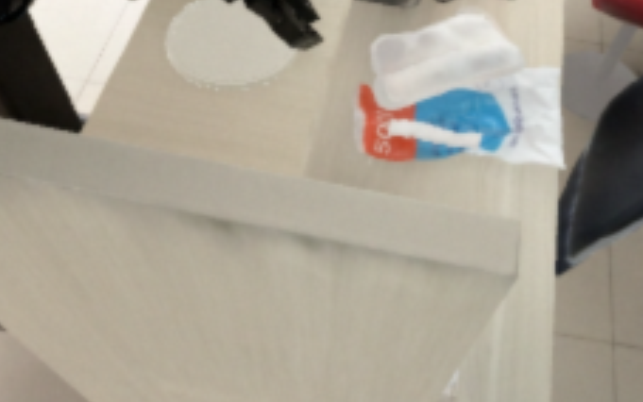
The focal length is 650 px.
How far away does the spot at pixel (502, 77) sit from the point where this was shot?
1109 millimeters
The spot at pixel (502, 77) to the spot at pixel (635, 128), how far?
261 millimeters
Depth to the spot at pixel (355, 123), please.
1043 millimeters
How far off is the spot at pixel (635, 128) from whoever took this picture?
1127 millimeters
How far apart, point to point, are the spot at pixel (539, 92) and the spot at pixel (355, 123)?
325 millimeters
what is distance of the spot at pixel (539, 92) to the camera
1084 millimeters
